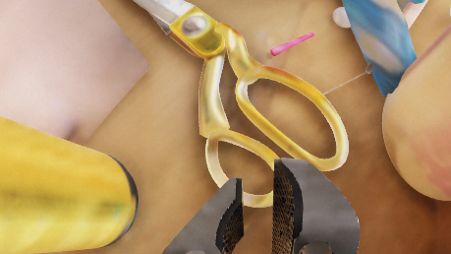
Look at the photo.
Question: What forward distance along the gripper's axis separates the fingertips from the blue striped strip seen at column 377, row 31 in m? Leave out the unit.
Answer: 0.056

Question: Sideways distance, fingertips to the blue striped strip seen at column 377, row 31 in m?
Answer: 0.060 right

Question: Along the approach axis only, how far from the fingertips to the gold handled scissors seen at column 208, row 38 in m? Leave out the unit.
Answer: 0.064

